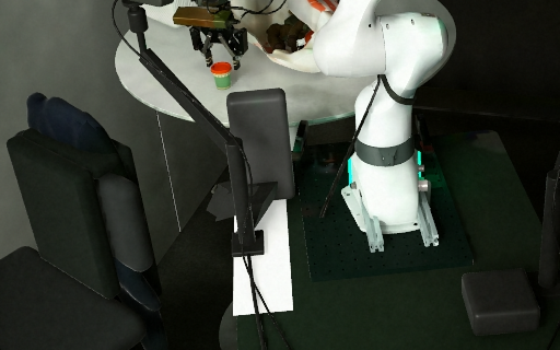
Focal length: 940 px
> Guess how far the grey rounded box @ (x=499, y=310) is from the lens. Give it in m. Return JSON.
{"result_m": 1.57}
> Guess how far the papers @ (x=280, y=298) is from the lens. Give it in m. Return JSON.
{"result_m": 1.72}
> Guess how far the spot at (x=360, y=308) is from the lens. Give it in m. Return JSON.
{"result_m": 1.68}
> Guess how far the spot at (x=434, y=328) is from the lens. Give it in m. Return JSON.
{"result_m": 1.62}
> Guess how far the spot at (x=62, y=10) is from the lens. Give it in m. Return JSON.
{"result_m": 2.72}
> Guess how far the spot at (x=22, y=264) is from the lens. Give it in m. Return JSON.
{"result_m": 2.16}
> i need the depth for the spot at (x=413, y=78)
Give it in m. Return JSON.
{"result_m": 1.77}
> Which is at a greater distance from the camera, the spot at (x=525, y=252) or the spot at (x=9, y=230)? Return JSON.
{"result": "spot at (x=9, y=230)"}
